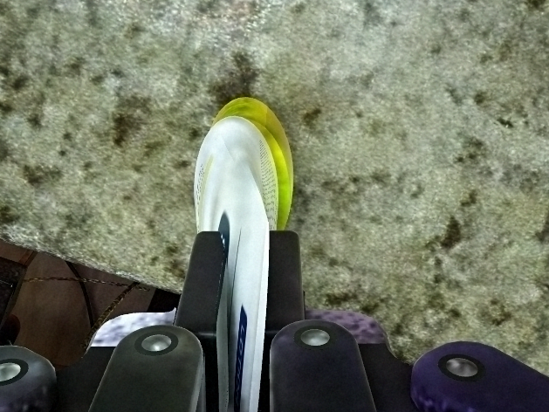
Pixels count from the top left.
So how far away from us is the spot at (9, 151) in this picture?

About 25.9 cm from the camera.

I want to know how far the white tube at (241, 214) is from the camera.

The white tube at (241, 214) sits about 11.0 cm away.

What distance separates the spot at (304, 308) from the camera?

Close to 10.7 cm.

